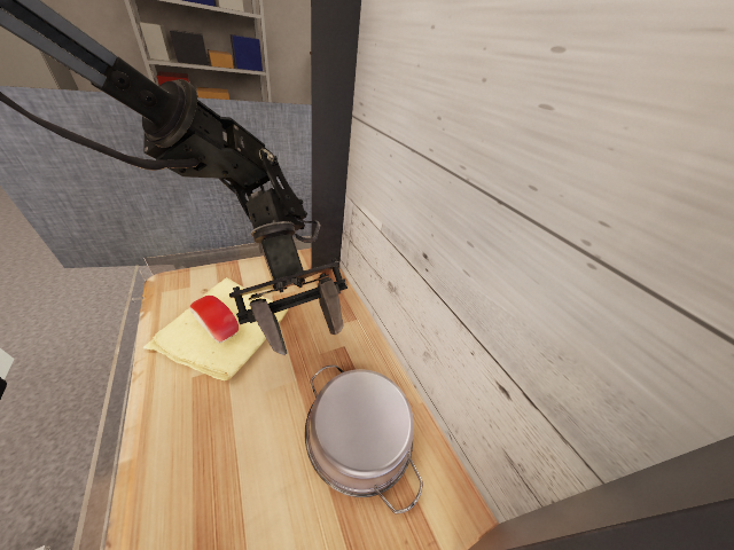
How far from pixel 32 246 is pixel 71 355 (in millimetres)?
749

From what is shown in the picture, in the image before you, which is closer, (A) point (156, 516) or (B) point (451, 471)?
(A) point (156, 516)

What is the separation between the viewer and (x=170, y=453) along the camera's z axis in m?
0.214

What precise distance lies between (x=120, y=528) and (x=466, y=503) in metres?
0.246

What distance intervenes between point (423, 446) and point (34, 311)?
1428 millimetres

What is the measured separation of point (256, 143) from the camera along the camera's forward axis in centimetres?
24.1

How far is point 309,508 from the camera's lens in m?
0.200

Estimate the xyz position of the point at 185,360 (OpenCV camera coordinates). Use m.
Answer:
(-0.180, 0.085, 0.267)

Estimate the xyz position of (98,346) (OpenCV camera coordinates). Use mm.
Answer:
(-889, 237, 891)

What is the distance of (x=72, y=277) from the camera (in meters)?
1.095

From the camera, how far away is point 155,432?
0.733 ft

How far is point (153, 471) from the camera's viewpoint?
0.670 feet

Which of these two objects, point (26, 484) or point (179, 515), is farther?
point (26, 484)

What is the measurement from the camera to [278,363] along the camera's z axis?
0.929 ft

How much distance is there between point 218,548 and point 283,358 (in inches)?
5.67

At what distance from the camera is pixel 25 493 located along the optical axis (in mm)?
611

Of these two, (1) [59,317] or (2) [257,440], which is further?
(1) [59,317]
